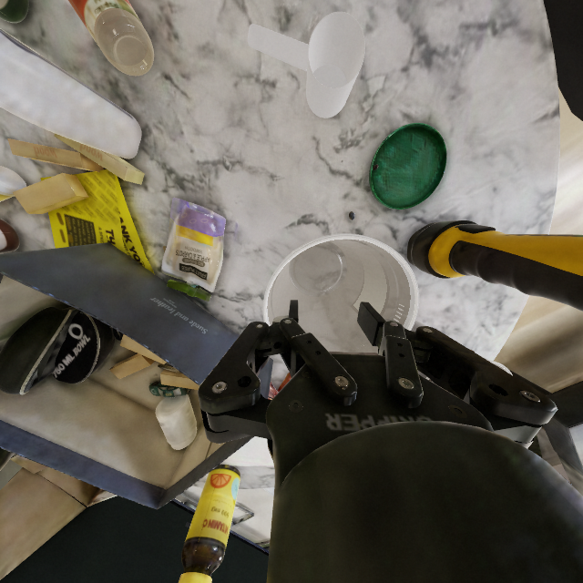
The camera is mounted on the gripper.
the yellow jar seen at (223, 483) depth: 40.9 cm
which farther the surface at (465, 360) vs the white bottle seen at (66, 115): the white bottle seen at (66, 115)
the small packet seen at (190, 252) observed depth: 23.3 cm
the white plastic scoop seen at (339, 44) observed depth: 16.5 cm
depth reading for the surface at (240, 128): 20.8 cm
